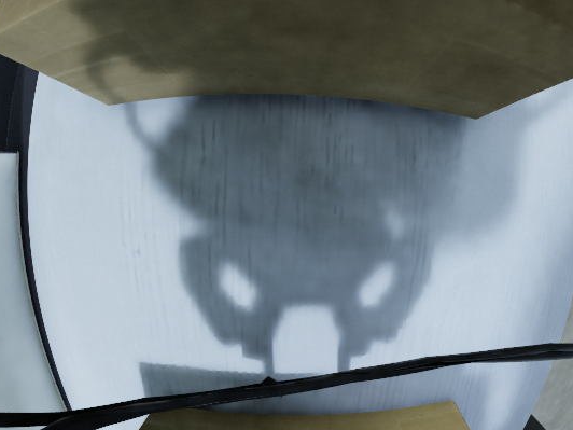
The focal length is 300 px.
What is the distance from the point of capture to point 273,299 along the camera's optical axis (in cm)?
16.3

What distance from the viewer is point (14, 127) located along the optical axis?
0.527ft

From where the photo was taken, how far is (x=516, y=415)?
0.166 m

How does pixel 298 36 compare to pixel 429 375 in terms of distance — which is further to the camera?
pixel 429 375

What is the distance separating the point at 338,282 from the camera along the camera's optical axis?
6.35 inches

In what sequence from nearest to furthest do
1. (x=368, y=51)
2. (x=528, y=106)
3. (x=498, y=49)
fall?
(x=498, y=49)
(x=368, y=51)
(x=528, y=106)

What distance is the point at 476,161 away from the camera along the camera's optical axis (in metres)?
0.153

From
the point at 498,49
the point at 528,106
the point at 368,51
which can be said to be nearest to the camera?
the point at 498,49

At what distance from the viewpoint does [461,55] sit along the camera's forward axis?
83mm

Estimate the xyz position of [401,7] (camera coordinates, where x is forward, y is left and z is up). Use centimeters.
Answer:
(6.5, -3.1, 5.9)

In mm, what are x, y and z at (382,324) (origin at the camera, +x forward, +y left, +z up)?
(162, -58, -65)

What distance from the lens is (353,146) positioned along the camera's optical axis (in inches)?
6.13

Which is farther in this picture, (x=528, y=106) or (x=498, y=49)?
(x=528, y=106)

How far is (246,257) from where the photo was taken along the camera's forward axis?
0.162 m

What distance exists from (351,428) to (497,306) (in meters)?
0.127

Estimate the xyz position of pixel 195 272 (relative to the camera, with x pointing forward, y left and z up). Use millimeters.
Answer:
(163, 53, -32)

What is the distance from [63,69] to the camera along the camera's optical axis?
0.309 ft

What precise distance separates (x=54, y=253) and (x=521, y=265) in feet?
1.076

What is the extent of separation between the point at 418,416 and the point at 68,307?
0.260 m

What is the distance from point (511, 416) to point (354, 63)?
0.300m

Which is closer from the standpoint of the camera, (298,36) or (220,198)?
(298,36)

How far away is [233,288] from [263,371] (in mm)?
58

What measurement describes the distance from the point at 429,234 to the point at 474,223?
1.29 inches
